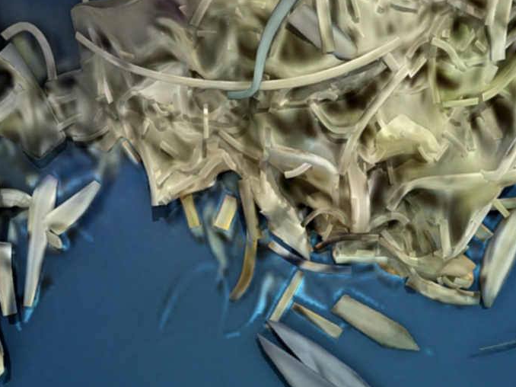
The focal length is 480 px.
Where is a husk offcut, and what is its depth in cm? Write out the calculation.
Location: (395, 337)
Endpoints: (337, 302), (416, 350)
Span in pixels = √((416 − 337)² + (350 − 302)²) = 92 px
Real span ≈ 5.2 cm
Depth = focal length × real span / span in pixels = 480 × 5.2 / 92 = 27.1 cm
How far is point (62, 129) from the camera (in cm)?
29.9
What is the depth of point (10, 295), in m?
0.28
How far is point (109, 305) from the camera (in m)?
0.29
